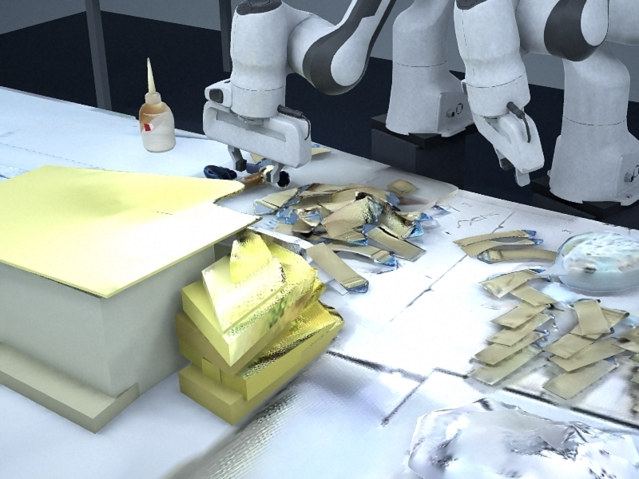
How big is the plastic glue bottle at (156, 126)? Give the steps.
Real size: about 9.5 cm
Opposite edges: (155, 104), (159, 153)
Size in pixels = sqrt((159 - 155)^2 + (153 - 104)^2) = 49 px
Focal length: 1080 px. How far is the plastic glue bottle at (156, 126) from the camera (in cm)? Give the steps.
Distance from the camera = focal length * real size / size in pixels = 1080 * 9.5 / 49 = 209.4 cm
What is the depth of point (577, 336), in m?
1.497
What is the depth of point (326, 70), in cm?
165.8
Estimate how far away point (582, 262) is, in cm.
161.0
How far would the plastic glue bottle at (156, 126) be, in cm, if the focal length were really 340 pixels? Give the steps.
Distance from the camera = focal length * real size / size in pixels = 340 * 9.5 / 49 = 65.9 cm
